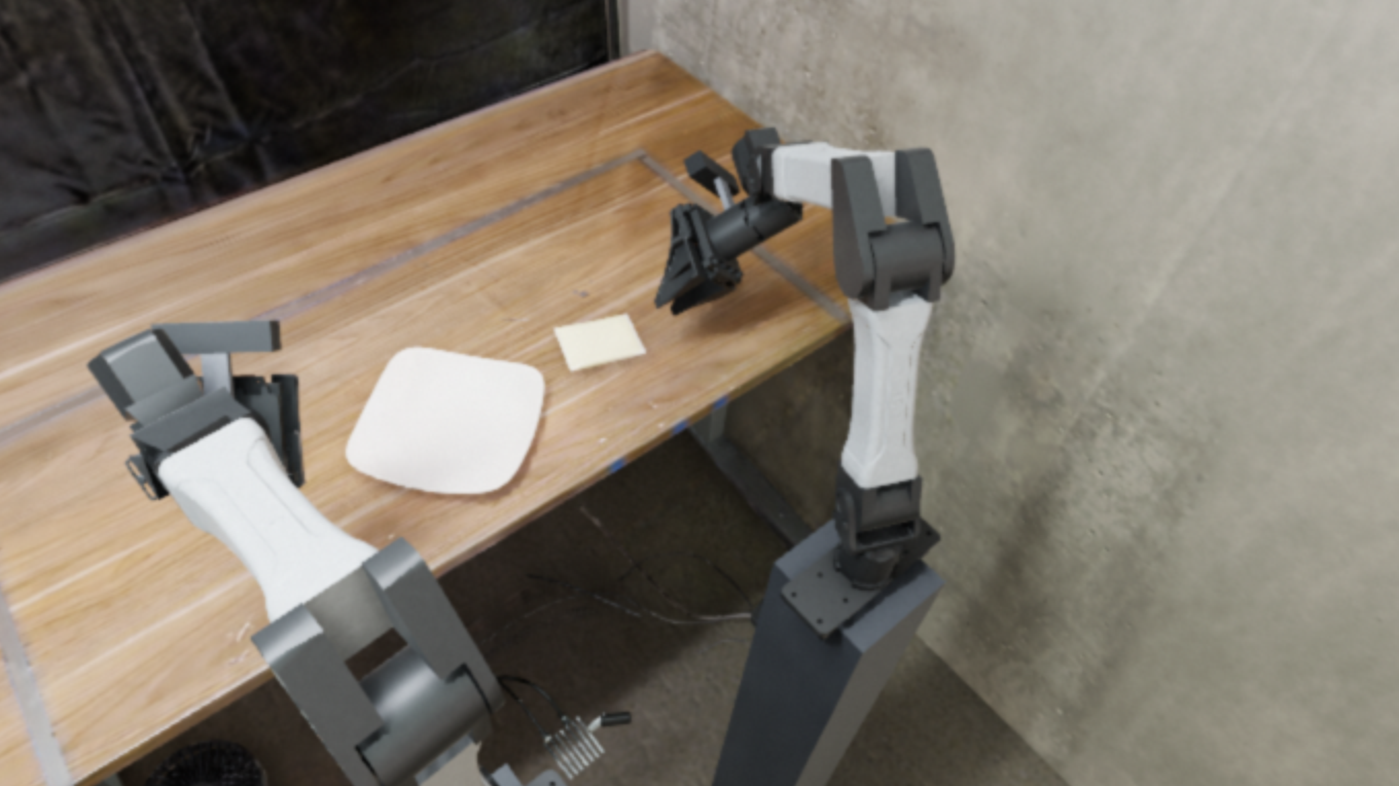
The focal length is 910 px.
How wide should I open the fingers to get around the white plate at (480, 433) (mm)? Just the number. 212
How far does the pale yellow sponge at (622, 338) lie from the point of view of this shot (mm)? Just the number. 1228
